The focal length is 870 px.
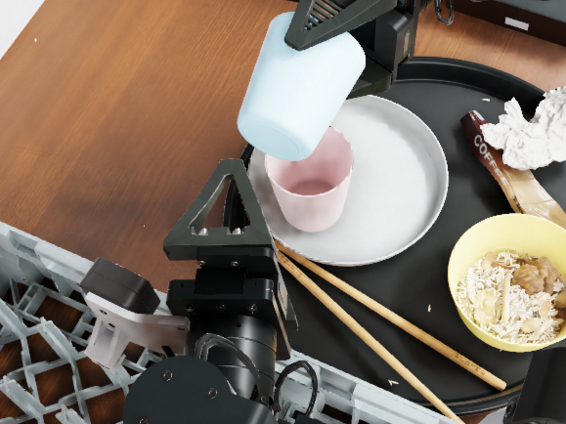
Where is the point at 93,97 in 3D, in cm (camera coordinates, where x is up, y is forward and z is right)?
(12.0, 89.9, -19.7)

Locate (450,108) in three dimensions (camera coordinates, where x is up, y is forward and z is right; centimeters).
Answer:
(10.2, 85.7, 16.5)

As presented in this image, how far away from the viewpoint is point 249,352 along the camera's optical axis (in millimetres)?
522

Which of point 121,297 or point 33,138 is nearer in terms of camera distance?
point 121,297

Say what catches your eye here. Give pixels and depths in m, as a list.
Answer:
- blue cup (301,99): 0.585 m
- wooden chopstick (343,287): 0.765 m
- yellow bowl (529,241): 0.762 m

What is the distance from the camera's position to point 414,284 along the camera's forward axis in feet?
2.52

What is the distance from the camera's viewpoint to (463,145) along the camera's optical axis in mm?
836

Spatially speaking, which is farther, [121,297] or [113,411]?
[113,411]

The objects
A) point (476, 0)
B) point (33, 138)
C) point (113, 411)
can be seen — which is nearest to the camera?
point (476, 0)

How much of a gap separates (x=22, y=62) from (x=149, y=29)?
0.14 meters

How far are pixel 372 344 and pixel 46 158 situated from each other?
0.38m

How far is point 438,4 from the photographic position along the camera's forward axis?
641 millimetres

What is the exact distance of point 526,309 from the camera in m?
0.73

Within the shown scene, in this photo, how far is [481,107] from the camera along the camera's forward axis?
855 mm

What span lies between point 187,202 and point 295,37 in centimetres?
28.4

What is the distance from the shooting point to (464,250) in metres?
0.75

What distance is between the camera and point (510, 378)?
2.373ft

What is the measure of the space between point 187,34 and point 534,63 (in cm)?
36.3
